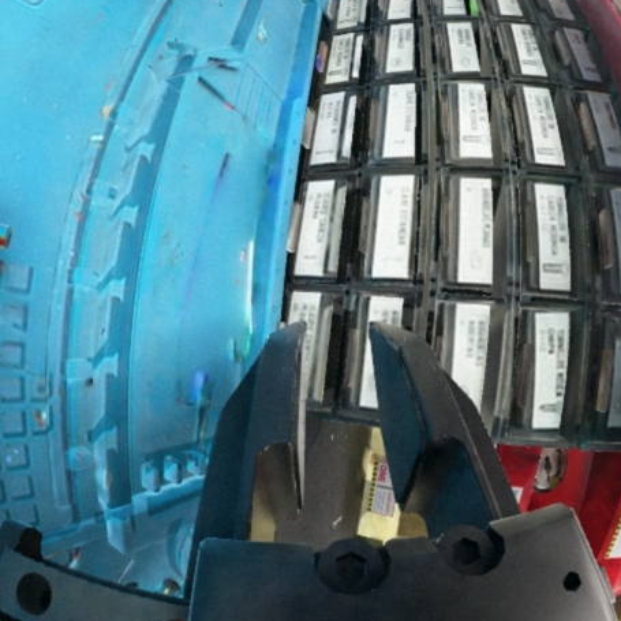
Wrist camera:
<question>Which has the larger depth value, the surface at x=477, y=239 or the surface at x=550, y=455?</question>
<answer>surface at x=550, y=455</answer>
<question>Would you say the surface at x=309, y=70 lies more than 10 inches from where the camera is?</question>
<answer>No</answer>
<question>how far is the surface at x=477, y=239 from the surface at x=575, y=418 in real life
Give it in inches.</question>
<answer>3.0</answer>
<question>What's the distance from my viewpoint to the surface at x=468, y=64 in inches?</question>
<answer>5.0</answer>
